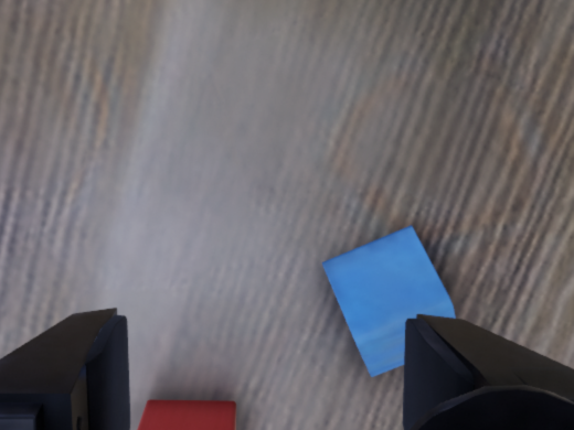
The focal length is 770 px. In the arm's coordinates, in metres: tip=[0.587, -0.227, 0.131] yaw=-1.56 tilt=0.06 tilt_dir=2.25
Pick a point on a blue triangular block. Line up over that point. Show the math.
Blue triangular block: at (374, 314)
Going straight down, the gripper lands at: (260, 266)
Error right in the image ≈ 0.032 m
Error up in the image ≈ -0.010 m
Image right, in the arm's axes = (cos(yaw), sin(yaw)) = (cos(-1.56), sin(-1.56)) = (0.011, -1.000)
Image up, in the arm's axes = (-sin(yaw), cos(yaw)) = (1.000, 0.011)
Move = error right * image right + error up * image up = 0.032 * (0.011, -1.000) + (-0.010) * (1.000, 0.011) = (-0.010, -0.032) m
New position = tip + move = (0.587, -0.227) + (-0.010, -0.032) = (0.577, -0.259) m
Length of the move = sqrt((-0.010)^2 + (-0.032)^2) = 0.034 m
Lined up already (within 0.02 m)? 0.034 >= 0.02, so no
